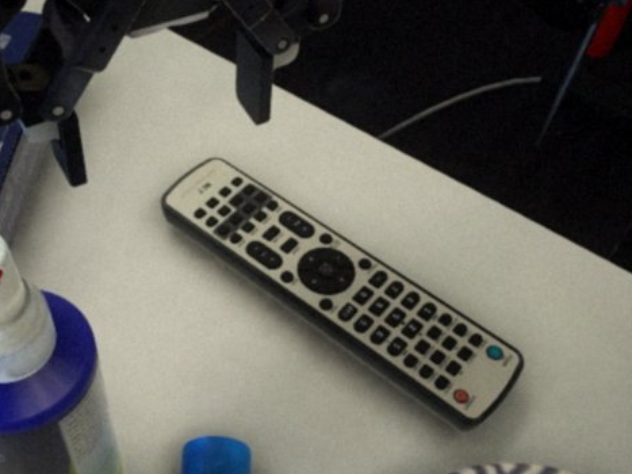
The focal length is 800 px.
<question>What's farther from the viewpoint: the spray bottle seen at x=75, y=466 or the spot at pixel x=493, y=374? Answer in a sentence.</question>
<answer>Between the spray bottle seen at x=75, y=466 and the spot at pixel x=493, y=374, the more distant from the lens is the spot at pixel x=493, y=374.</answer>
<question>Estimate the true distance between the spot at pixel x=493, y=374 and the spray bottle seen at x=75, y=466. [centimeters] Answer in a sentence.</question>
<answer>The 3D distance between the spot at pixel x=493, y=374 and the spray bottle seen at x=75, y=466 comes to 20.6 centimetres.</answer>
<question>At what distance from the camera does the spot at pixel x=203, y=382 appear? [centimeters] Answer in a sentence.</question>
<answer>The spot at pixel x=203, y=382 has a depth from the camera of 39.3 centimetres.</answer>
